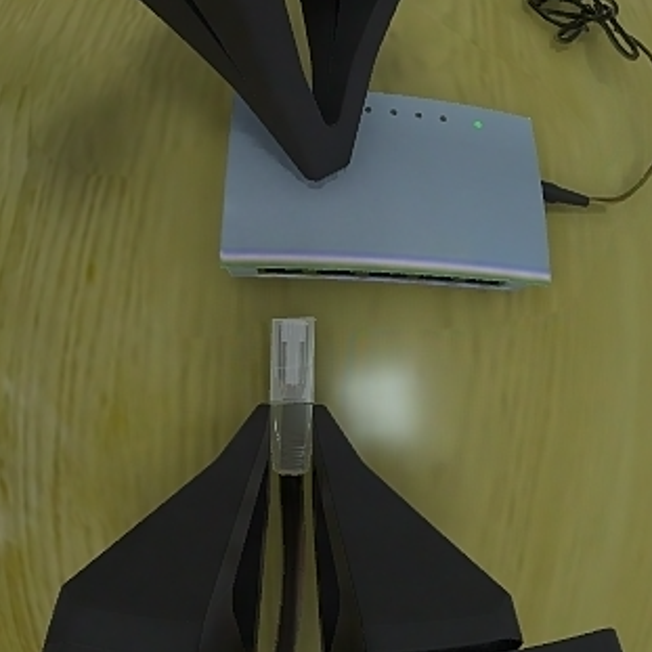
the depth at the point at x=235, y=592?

8 centimeters, roughly.

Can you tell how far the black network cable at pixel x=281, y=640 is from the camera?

Close to 11 centimeters.

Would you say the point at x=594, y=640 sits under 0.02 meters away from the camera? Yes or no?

No

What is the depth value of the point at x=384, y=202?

The depth is 12 centimeters.

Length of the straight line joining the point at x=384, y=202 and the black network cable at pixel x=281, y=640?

I'd say 13 centimeters.

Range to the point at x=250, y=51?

Roughly 8 centimeters.

